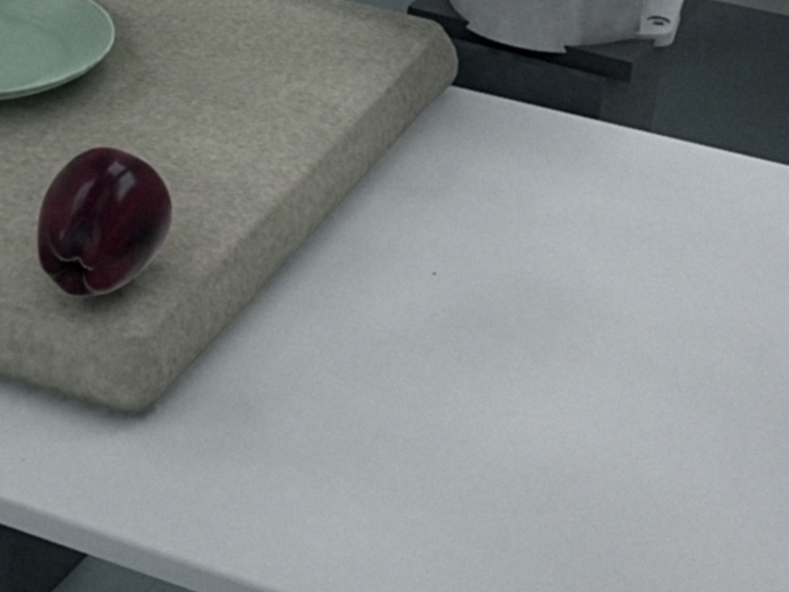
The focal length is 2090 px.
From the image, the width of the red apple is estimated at 80 mm.
